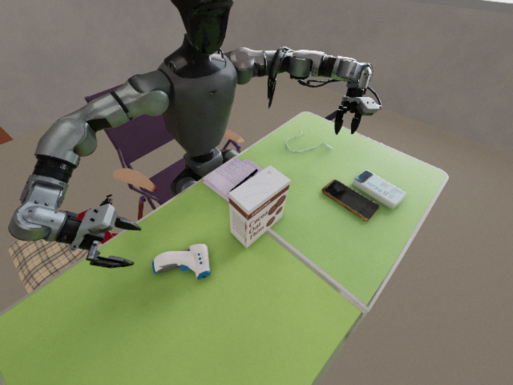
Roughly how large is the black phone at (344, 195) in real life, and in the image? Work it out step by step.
Actual size ≈ 16.2 cm
Opposite edges: (327, 184), (373, 214)
Apparent size = sqrt((373 - 327)^2 + (214 - 184)^2) = 55 px
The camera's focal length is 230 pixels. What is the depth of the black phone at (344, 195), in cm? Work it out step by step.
Depth = focal length * actual size / apparent size = 230 * 16.2 / 55 = 67.7 cm
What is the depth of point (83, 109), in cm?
47.7
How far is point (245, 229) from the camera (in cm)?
55.8
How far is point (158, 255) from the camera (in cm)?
59.0
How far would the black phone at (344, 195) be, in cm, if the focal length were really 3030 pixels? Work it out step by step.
Depth = focal length * actual size / apparent size = 3030 * 16.2 / 55 = 892.5 cm
